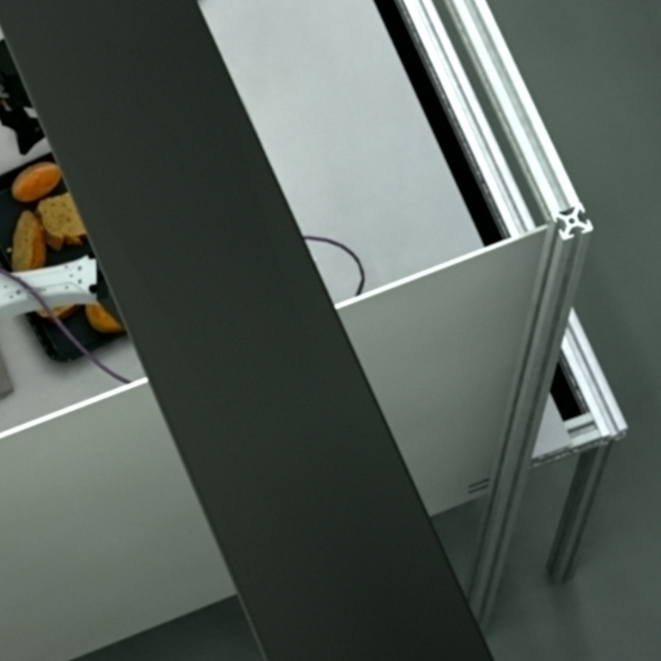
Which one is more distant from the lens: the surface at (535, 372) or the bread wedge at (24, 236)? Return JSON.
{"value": "bread wedge at (24, 236)"}

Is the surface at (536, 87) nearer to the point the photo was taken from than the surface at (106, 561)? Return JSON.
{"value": false}

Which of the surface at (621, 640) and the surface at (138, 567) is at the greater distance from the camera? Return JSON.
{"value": "surface at (621, 640)"}

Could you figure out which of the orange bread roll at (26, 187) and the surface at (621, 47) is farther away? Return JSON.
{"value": "surface at (621, 47)"}

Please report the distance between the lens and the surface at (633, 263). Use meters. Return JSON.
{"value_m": 5.45}

